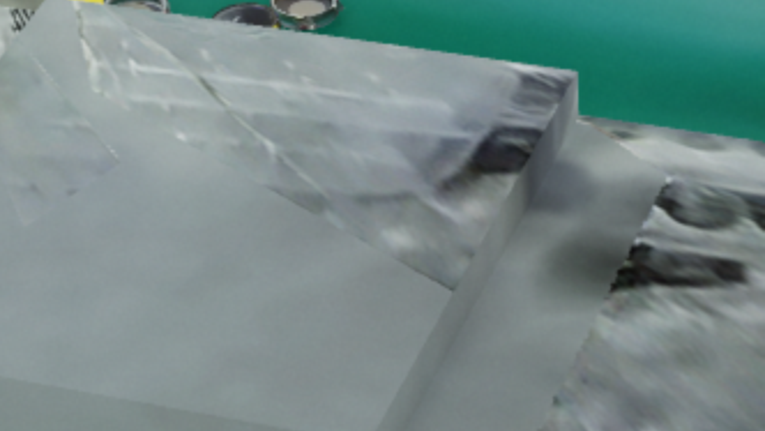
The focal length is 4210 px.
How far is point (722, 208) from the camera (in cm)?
259.2
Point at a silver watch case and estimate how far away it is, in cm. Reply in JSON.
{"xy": [293, 1], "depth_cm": 292.5}
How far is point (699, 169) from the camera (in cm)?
263.3
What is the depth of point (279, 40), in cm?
275.4
